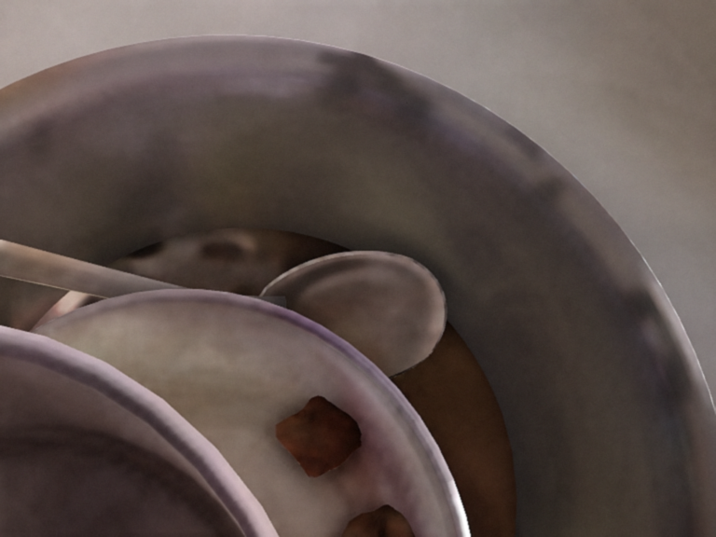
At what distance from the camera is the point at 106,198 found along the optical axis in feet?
0.73

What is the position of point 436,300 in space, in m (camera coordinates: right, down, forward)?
(0.022, 0.009, 0.220)

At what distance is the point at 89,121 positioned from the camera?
0.19 meters

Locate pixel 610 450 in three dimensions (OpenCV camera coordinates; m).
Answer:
(0.056, 0.041, 0.178)

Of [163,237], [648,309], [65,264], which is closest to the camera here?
[648,309]

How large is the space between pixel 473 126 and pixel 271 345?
75 mm

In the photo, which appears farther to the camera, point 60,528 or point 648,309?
point 648,309

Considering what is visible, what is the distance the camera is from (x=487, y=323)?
0.22 meters

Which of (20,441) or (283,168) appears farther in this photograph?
(283,168)

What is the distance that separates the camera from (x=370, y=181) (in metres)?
0.21

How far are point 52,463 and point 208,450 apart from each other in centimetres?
5.8

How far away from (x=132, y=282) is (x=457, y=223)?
0.271 feet

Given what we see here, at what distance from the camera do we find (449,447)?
0.22 meters

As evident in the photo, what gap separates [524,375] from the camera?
211 mm

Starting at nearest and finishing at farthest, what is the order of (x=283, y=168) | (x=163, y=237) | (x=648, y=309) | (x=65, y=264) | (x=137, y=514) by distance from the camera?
(x=137, y=514) < (x=648, y=309) < (x=65, y=264) < (x=283, y=168) < (x=163, y=237)

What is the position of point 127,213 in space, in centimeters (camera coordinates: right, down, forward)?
(-6.7, -1.6, 23.1)

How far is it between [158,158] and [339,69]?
0.06 meters

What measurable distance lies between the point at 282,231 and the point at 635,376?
0.373ft

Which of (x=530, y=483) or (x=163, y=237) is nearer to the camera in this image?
(x=530, y=483)

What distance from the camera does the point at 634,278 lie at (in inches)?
6.46

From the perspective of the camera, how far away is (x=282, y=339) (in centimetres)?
19.6

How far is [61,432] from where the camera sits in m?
0.13

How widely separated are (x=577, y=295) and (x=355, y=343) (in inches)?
2.92
